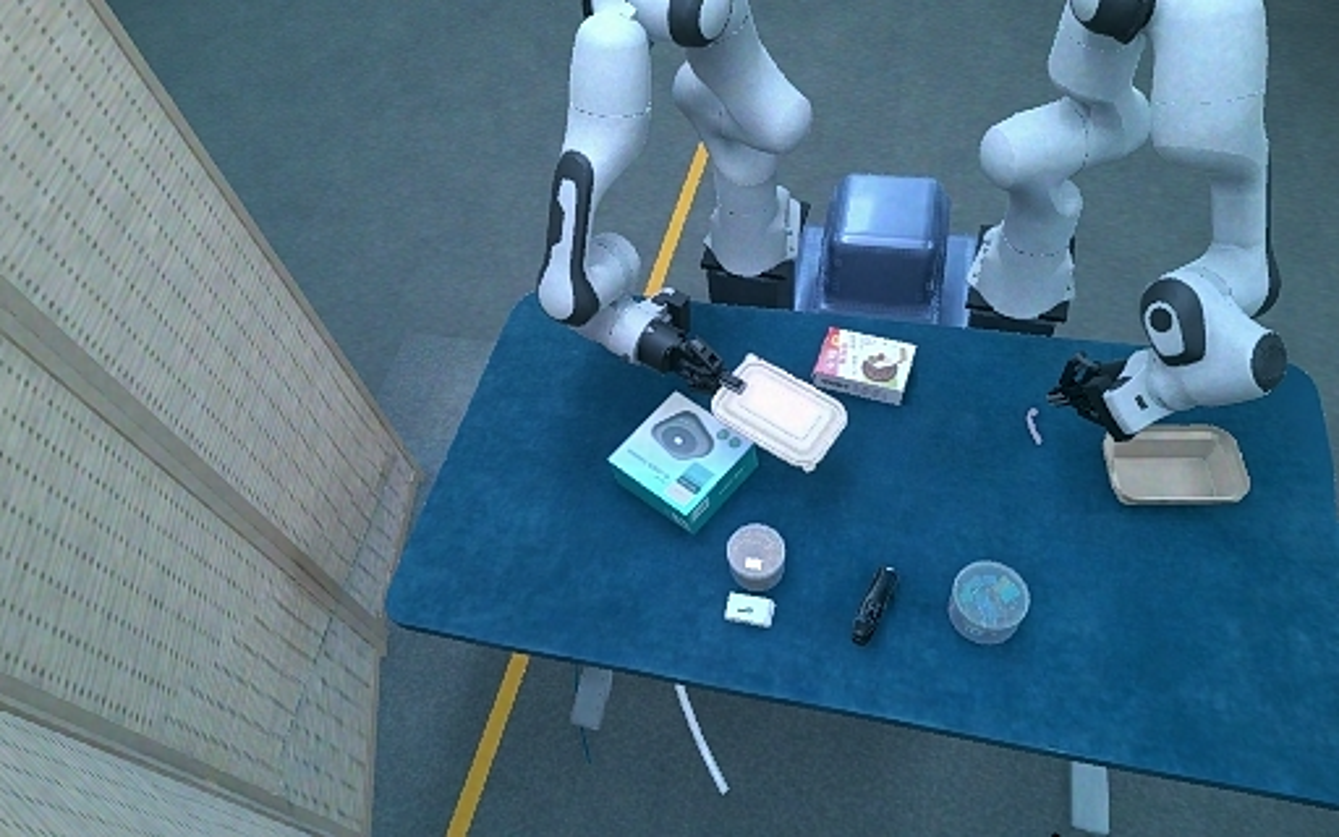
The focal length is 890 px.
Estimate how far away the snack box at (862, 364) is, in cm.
147.7
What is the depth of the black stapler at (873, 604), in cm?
127.7
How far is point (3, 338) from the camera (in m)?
1.109
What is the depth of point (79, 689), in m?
1.137
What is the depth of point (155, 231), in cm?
140.2
